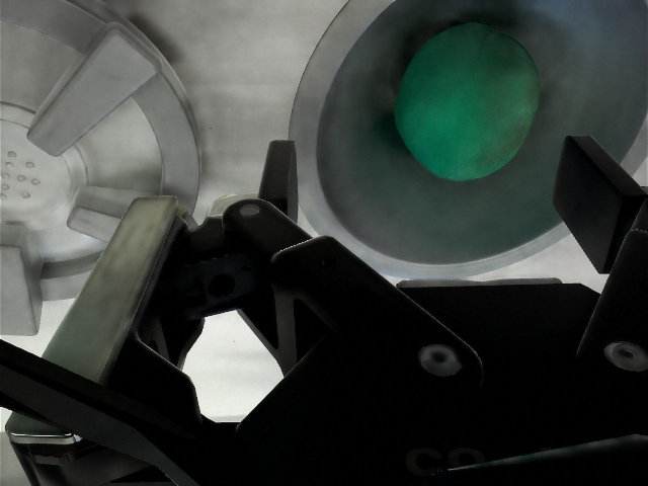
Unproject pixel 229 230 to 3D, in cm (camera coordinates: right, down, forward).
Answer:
(-2.0, -0.3, 11.8)

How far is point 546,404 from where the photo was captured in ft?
0.258

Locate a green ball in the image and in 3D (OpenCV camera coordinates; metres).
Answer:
(457, 75), at (0.054, -0.068, 0.231)

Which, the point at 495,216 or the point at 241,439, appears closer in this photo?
the point at 241,439

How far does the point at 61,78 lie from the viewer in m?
0.181

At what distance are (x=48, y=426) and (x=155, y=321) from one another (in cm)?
3.2

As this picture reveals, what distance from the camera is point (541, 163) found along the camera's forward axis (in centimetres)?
29.1

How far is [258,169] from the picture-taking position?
8.97 inches

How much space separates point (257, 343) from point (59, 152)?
150 mm

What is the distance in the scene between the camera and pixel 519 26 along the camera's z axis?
10.47 inches

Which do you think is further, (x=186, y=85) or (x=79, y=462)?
(x=186, y=85)

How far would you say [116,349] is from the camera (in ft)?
0.272

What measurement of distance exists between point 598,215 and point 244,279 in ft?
0.284

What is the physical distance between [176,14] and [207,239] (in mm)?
99

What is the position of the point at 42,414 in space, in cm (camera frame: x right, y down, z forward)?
(-2.8, 1.7, 5.7)

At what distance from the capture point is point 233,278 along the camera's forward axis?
12.1cm

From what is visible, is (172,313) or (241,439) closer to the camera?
(241,439)

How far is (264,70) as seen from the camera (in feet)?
0.661
